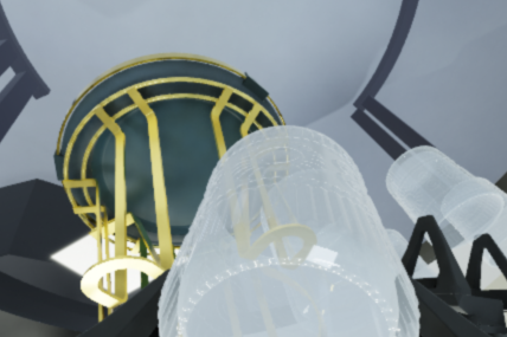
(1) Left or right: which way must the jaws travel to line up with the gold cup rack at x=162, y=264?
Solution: left
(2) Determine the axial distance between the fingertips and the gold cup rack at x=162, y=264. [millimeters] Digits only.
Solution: 38
